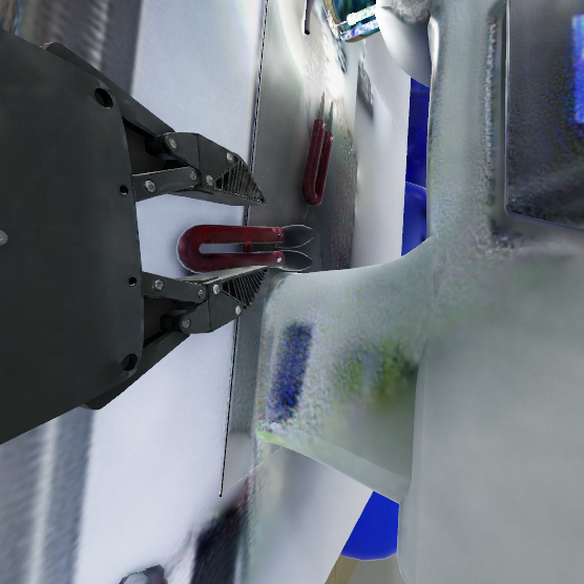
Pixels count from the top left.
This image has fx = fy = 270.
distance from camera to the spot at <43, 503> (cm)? 14.6 centimeters
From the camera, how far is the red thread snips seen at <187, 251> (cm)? 16.6 centimeters
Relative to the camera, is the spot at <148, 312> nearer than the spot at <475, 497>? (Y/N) Y
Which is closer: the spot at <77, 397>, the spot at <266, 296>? the spot at <77, 397>
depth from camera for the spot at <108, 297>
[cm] 7.7 centimeters
